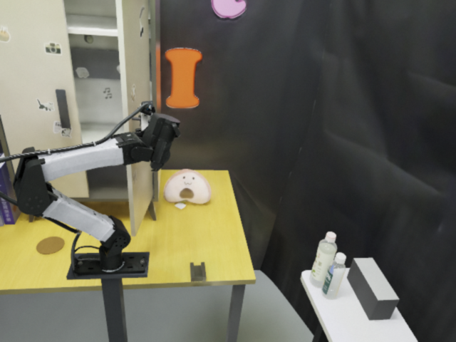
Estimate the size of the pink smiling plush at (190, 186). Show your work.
True size ≈ 21.7 cm
Opposite edges: (163, 194), (207, 182)
Size in pixels = √((207 − 163)² + (194 − 182)²) = 46 px
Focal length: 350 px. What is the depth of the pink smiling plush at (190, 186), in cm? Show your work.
Depth = focal length × true size ÷ size in pixels = 350 × 21.7 ÷ 46 = 165.1 cm
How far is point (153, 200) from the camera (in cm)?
147.4
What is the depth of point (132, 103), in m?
1.066
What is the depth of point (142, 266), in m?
1.049
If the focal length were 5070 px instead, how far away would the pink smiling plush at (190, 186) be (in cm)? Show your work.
Depth = focal length × true size ÷ size in pixels = 5070 × 21.7 ÷ 46 = 2391.7 cm
